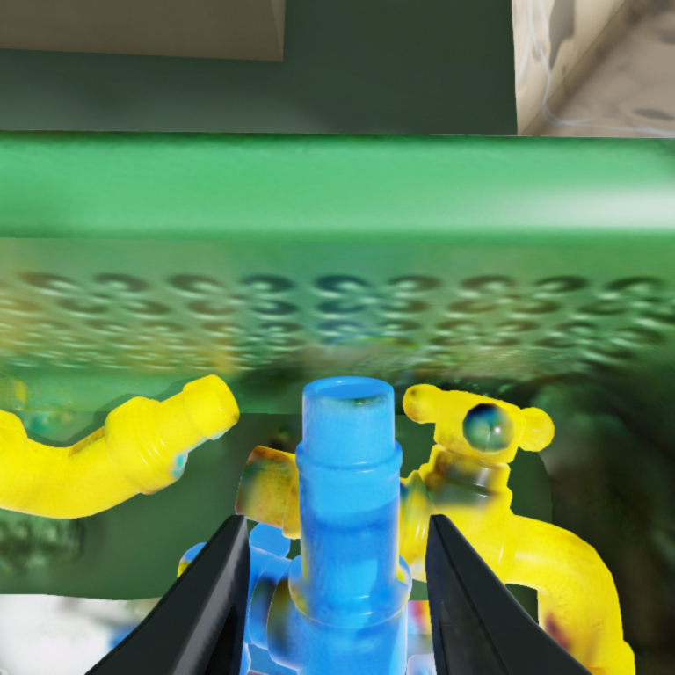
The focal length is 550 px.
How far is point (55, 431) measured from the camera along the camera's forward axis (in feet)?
0.499

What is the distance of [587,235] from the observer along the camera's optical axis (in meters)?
0.068

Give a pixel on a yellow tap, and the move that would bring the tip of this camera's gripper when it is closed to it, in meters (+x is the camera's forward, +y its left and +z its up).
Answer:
(55, 480), offset (0.028, 0.070, 0.004)

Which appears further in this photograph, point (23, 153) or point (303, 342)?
point (303, 342)

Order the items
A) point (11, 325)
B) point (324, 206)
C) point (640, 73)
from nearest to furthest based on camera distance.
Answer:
point (324, 206) < point (11, 325) < point (640, 73)

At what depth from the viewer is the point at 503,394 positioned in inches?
5.91

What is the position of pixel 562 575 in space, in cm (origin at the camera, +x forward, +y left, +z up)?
(12.9, -5.3, -5.6)

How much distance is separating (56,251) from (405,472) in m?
0.109

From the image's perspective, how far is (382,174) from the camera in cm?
6.7

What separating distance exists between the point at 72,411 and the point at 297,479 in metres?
0.068

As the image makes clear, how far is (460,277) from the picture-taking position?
0.080m

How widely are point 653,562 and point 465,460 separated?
0.162ft

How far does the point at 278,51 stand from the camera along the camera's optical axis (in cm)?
32.2

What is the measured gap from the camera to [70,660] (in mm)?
144

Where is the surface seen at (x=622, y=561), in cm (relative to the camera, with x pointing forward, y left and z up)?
(13.8, -7.2, -5.6)

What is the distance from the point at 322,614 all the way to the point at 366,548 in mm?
16

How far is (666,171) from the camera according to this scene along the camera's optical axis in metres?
0.068

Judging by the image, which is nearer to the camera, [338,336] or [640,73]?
[338,336]
